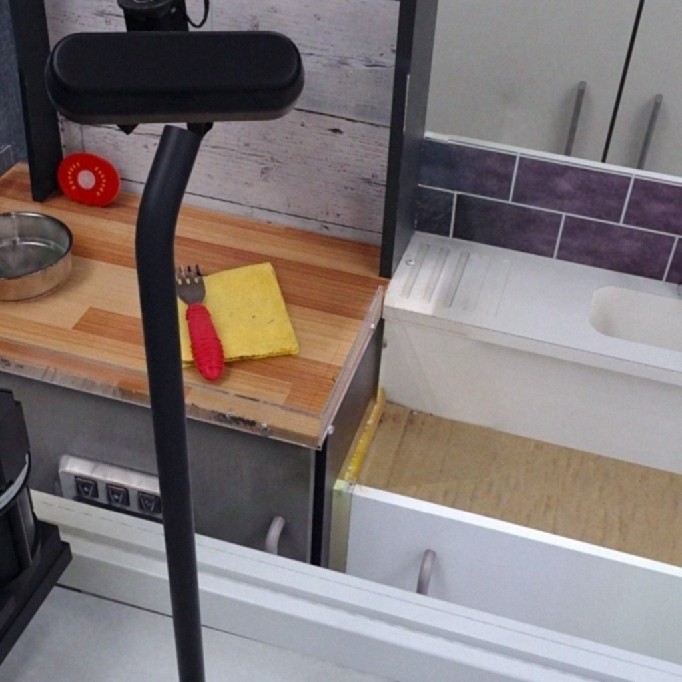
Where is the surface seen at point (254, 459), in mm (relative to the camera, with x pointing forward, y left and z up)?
(795, 68, -94)

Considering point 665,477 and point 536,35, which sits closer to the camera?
point 665,477

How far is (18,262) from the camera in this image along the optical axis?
87.1 centimetres

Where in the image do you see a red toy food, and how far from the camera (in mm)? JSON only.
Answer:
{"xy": [77, 170], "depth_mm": 935}

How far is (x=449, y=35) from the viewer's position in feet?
4.485

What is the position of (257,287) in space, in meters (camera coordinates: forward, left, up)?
(0.849, 0.071, 0.045)

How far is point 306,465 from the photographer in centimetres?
78.2

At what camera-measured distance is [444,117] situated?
144.3cm

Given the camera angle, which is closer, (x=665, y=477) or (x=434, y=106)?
(x=665, y=477)

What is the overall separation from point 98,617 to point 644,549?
1.423 ft

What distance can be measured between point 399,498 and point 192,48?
55.2 centimetres

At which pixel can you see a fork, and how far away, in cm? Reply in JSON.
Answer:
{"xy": [208, 368], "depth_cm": 75.9}

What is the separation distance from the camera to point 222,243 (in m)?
0.909

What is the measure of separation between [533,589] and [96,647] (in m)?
0.386

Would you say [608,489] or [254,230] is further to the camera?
[254,230]

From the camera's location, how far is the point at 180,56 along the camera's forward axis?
354mm

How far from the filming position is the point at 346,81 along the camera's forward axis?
826mm

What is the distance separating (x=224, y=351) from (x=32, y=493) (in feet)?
0.602

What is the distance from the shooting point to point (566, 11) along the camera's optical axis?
1.301 m
